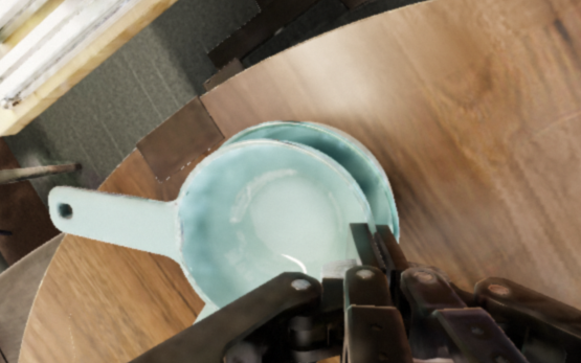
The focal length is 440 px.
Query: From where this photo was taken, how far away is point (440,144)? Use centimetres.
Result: 21.6cm
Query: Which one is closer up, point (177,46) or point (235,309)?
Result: point (235,309)
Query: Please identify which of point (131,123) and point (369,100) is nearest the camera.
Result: point (369,100)
